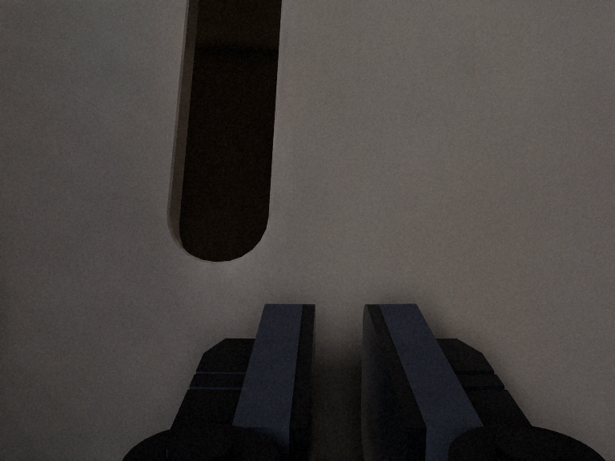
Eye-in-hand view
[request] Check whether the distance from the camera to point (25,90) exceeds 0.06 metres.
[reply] Yes
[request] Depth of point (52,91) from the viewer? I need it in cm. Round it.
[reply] Around 12 centimetres
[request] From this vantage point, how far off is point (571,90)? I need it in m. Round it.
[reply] Around 0.12 metres
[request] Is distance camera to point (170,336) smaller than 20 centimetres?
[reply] Yes
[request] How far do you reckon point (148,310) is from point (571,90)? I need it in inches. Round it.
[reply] Around 3 inches
